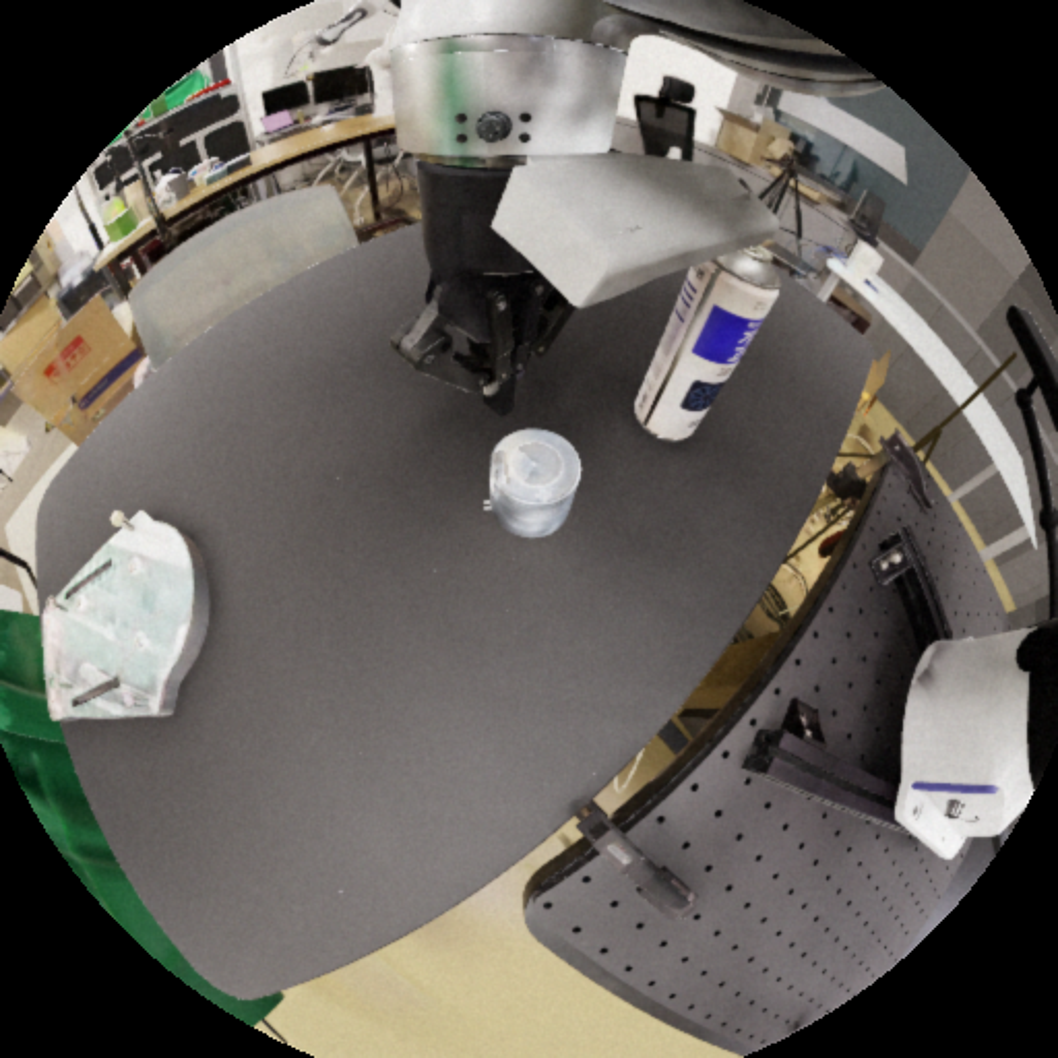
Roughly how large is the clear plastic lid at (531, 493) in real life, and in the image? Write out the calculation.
Physical size ≈ 7.4 cm
Edge pixels: (524, 537), (542, 430)
Size in the image = √((542 - 524)² + (537 - 430)²) = 109 px
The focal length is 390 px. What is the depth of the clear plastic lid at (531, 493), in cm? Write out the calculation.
Distance = focal length × physical size / size in the image = 390 × 7.4 / 109 = 26.5 cm
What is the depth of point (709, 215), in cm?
8.6
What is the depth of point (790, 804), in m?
0.188
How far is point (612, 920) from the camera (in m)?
0.157
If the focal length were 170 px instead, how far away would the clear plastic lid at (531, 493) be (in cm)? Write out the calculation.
Distance = focal length × physical size / size in the image = 170 × 7.4 / 109 = 11.5 cm
